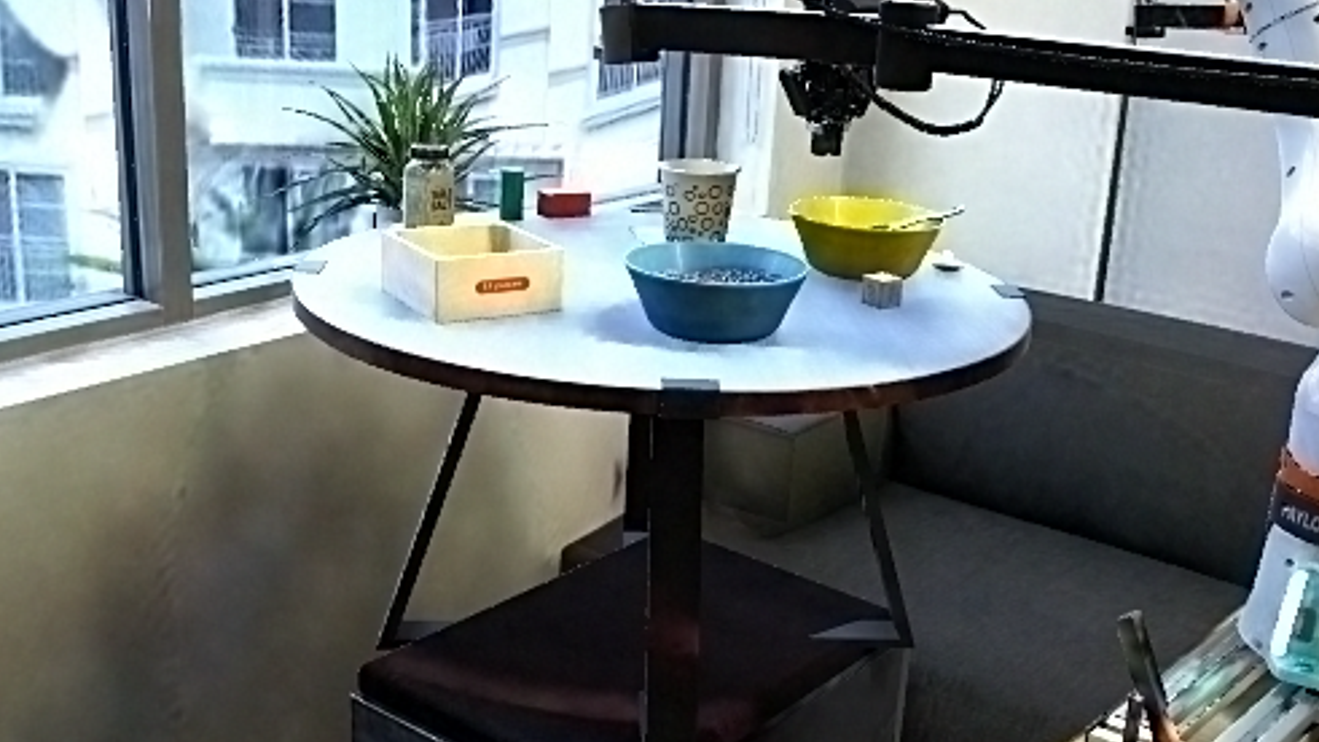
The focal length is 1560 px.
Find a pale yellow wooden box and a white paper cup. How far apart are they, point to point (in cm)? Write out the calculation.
Pale yellow wooden box: pixel (431, 267), depth ≈ 142.6 cm
White paper cup: pixel (699, 208), depth ≈ 165.6 cm
Difference across the image ≈ 24.9 cm
Depth difference = 165.6 − 142.6 = 23.0 cm
Straight-line distance = √(difference across the image² + depth difference²) = √(24.9² + 23.0²) = 33.9 cm
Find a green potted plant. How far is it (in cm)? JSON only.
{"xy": [409, 98], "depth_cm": 217.5}
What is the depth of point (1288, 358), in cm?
268.0
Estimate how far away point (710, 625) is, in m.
1.802
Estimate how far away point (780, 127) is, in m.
3.002
